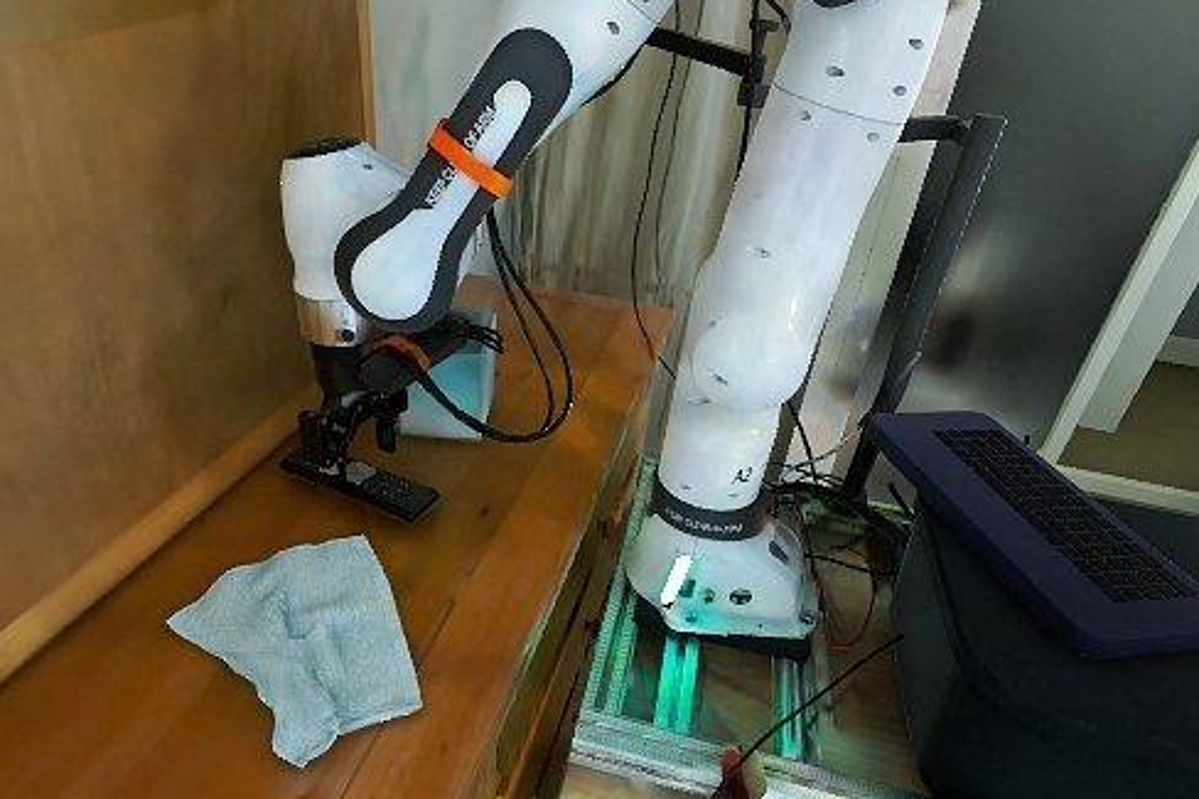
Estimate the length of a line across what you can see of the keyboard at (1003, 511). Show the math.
Real size ≈ 37.3 cm
Edges: (882, 413), (1176, 651)
Size in pixels = √((1176 - 882)² + (651 - 413)²) = 378 px
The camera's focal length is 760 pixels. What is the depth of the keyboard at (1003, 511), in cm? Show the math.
Distance = focal length · real size / size in pixels = 760 · 37.3 / 378 = 75.0 cm
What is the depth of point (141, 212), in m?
0.659
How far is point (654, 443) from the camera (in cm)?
209.7
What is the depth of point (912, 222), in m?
1.765
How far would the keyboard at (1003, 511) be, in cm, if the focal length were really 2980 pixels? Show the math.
Distance = focal length · real size / size in pixels = 2980 · 37.3 / 378 = 294.1 cm
